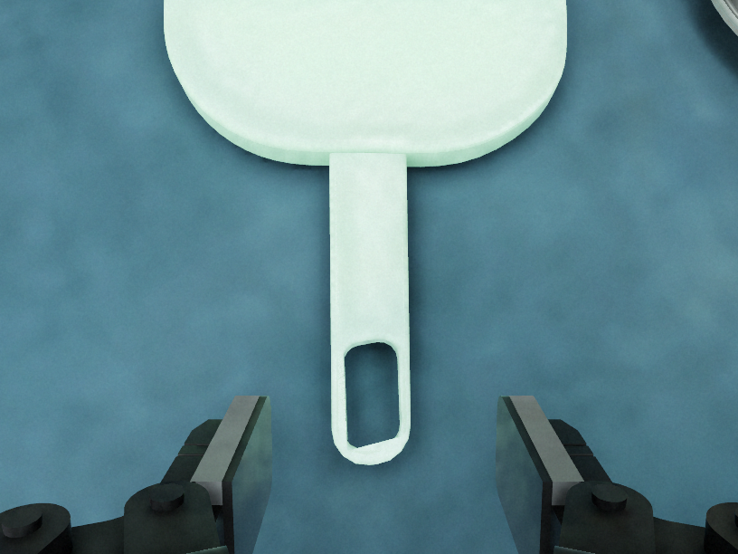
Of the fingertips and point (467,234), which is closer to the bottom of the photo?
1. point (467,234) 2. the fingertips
2. the fingertips

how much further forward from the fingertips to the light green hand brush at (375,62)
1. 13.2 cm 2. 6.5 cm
2. 6.5 cm

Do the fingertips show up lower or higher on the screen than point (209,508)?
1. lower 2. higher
2. higher

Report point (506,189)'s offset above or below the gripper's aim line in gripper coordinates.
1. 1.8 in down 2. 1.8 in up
2. 1.8 in up

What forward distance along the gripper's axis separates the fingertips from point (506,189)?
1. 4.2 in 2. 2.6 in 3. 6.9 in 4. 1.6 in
2. 2.6 in

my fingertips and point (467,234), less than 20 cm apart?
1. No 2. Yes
2. Yes

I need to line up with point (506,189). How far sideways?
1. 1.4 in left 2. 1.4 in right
2. 1.4 in right

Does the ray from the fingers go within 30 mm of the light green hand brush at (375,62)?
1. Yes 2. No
2. No

